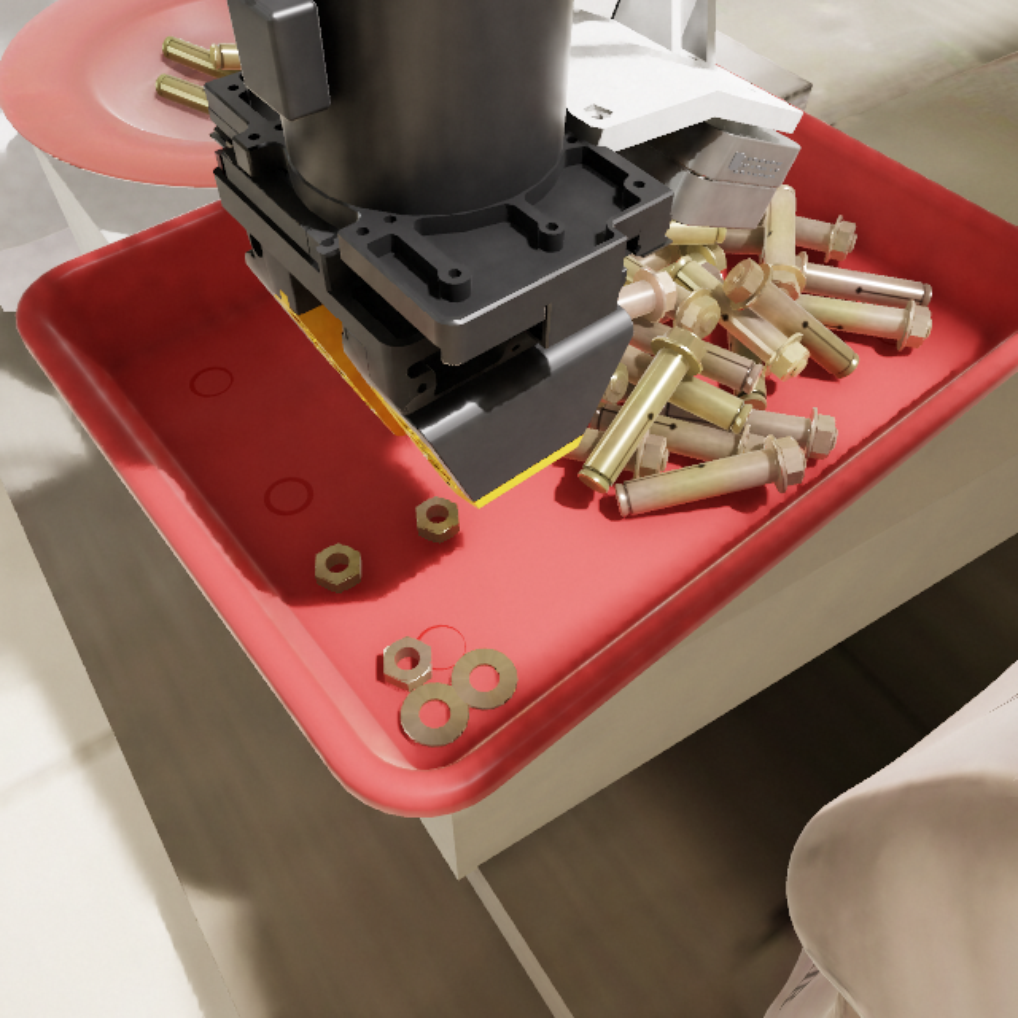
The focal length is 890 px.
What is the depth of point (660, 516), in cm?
29.2
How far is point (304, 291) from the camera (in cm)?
21.0
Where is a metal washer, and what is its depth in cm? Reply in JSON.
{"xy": [466, 662], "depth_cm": 25.7}
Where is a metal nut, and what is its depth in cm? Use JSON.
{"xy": [449, 532], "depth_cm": 28.2}
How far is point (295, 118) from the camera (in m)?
0.149
